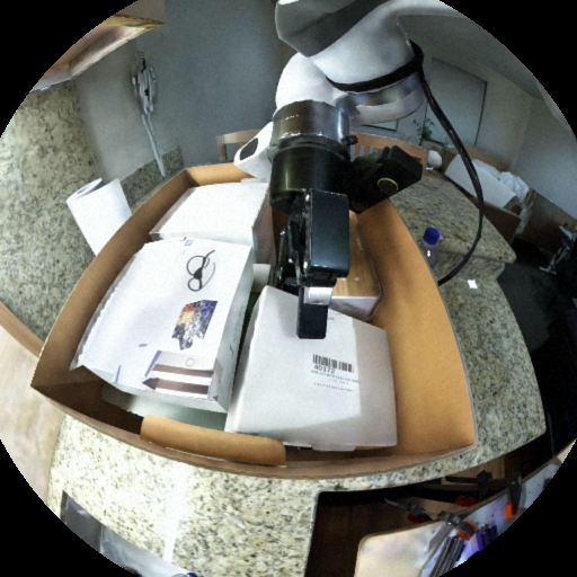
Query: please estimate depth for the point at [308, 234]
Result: 5.4 in
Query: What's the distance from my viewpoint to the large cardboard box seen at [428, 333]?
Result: 5.9 in
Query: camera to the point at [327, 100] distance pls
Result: 6.4 in
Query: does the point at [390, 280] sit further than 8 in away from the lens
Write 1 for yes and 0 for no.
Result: 1
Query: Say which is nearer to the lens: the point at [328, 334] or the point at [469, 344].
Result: The point at [328, 334]
